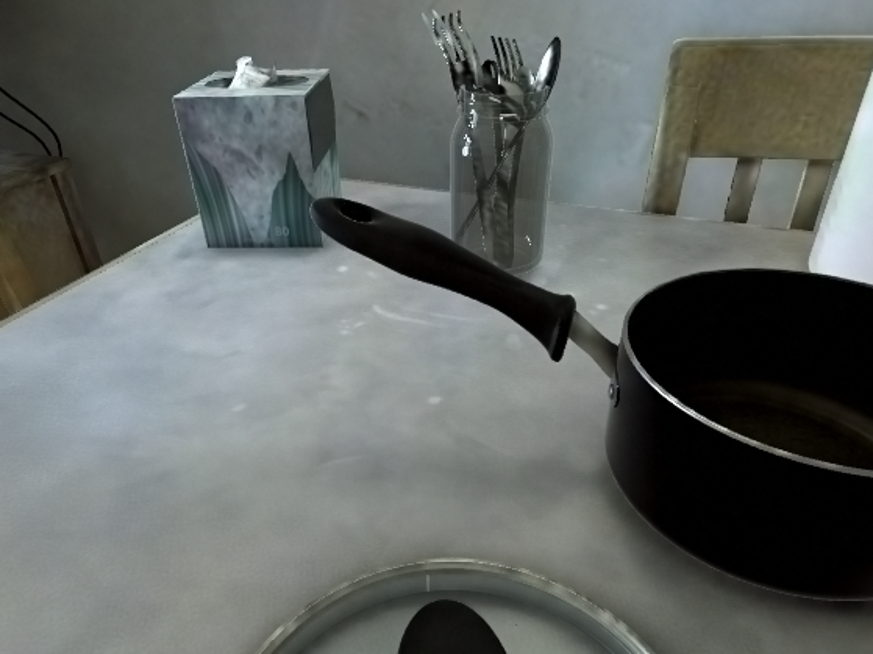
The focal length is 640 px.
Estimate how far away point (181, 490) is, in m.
0.335
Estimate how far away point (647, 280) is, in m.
0.512
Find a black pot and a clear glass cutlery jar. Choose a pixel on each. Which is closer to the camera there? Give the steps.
Black pot: pixel (862, 497), depth ≈ 22.3 cm
Clear glass cutlery jar: pixel (494, 219), depth ≈ 48.9 cm
Depths: 22.3 < 48.9
Answer: black pot
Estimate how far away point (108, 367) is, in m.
0.433
